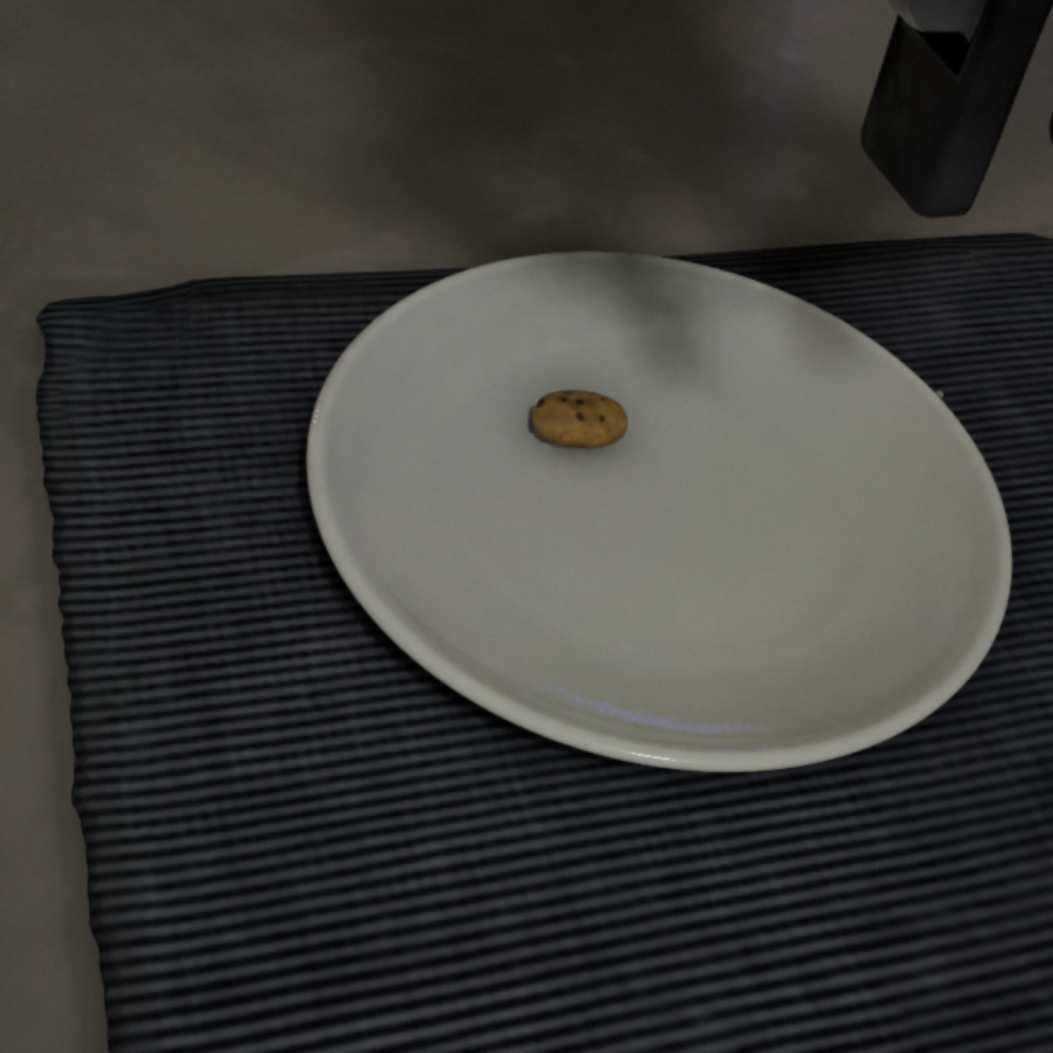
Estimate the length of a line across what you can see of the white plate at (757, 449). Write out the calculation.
True size ≈ 13.7 cm
Edges: (316, 397), (1000, 625)
Apparent size = √((1000 − 316)² + (625 − 397)²) = 721 px
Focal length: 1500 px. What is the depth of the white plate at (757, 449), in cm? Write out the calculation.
Depth = focal length × true size / apparent size = 1500 × 13.7 / 721 = 28.5 cm
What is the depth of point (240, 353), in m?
0.321
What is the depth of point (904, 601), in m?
0.288
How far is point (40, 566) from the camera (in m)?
0.278
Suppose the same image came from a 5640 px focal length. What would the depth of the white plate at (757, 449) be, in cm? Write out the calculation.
Depth = focal length × true size / apparent size = 5640 × 13.7 / 721 = 107.2 cm
